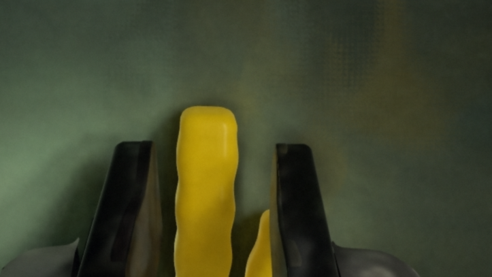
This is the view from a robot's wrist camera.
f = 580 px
Tell the distance of the fingers tips to pixel x=64, y=203. Measure in inches.
1.4in
Tell the distance of the fingers tips to pixel x=85, y=71. Measure in inches.
1.2in
Tell the distance of the fingers tips to pixel x=230, y=35. Measure in inches.
1.1in
